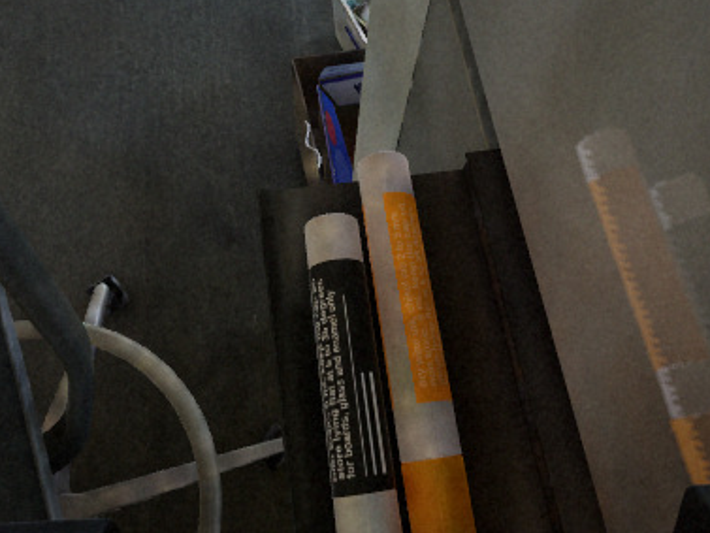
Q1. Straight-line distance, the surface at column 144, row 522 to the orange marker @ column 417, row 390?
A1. 0.964 m.

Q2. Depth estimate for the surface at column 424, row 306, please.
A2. 0.170 m.

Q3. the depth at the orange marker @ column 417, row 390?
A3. 0.162 m.

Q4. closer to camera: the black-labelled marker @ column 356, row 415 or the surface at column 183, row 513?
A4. The black-labelled marker @ column 356, row 415.

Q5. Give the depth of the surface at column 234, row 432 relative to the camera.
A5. 1.029 m.

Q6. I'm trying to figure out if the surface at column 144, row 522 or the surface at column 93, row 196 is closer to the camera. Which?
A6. The surface at column 144, row 522.

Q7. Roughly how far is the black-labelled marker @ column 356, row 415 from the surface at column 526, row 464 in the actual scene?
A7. 0.054 m.

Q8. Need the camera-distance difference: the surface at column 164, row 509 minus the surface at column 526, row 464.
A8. 0.812 m.

